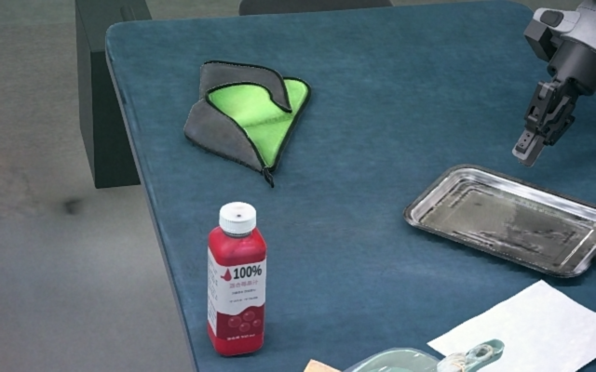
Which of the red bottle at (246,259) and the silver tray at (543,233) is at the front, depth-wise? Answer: the red bottle
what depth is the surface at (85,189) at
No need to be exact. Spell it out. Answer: three hundred sixty-five centimetres
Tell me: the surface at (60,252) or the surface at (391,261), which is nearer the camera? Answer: the surface at (391,261)
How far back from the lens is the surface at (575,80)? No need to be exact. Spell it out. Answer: two hundred twenty-three centimetres
